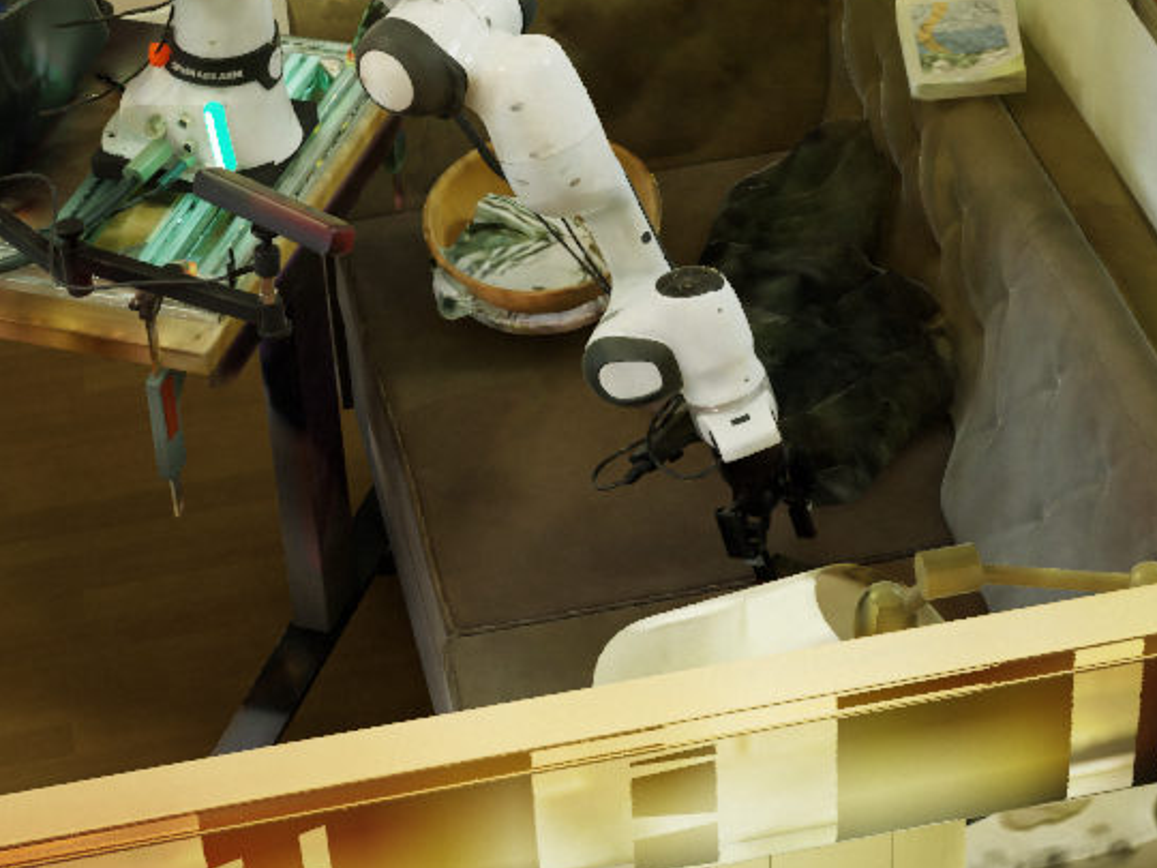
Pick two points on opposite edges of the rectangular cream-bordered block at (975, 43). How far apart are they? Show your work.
True size ≈ 13.3 cm
Edge pixels: (902, 50), (1019, 40)
Size in pixels = √((1019 − 902)² + (50 − 40)²) = 117 px
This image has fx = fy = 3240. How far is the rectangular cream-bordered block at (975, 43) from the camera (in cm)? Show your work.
Distance from the camera = focal length × true size / size in pixels = 3240 × 13.3 / 117 = 368.3 cm
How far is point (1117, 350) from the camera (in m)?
3.300
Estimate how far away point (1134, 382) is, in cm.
325.6
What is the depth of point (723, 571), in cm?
352.8
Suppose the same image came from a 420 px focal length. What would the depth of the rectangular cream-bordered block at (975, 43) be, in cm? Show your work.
Distance from the camera = focal length × true size / size in pixels = 420 × 13.3 / 117 = 47.7 cm
